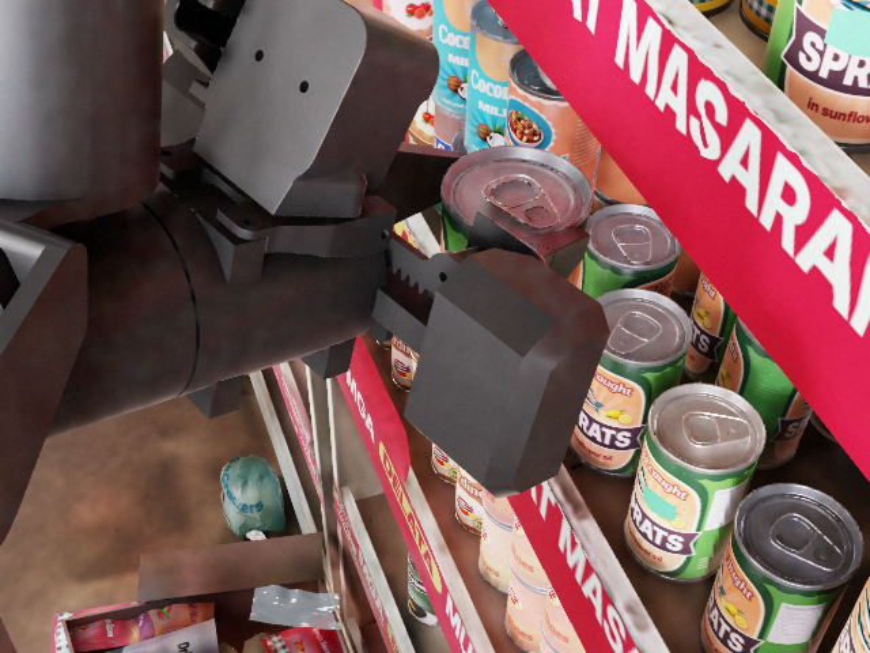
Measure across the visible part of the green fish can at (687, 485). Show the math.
Physical size ≈ 10.1 cm
Opposite edges: (657, 576), (720, 386)
Apparent size = √((720 − 657)² + (576 − 386)²) = 200 px
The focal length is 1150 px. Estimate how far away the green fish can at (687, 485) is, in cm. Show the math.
Depth = focal length × physical size ÷ apparent size = 1150 × 10.1 ÷ 200 = 58.1 cm
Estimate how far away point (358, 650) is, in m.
1.41
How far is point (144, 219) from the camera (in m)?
0.29
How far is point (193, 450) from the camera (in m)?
1.80
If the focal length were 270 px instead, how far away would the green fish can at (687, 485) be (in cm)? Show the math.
Depth = focal length × physical size ÷ apparent size = 270 × 10.1 ÷ 200 = 13.6 cm
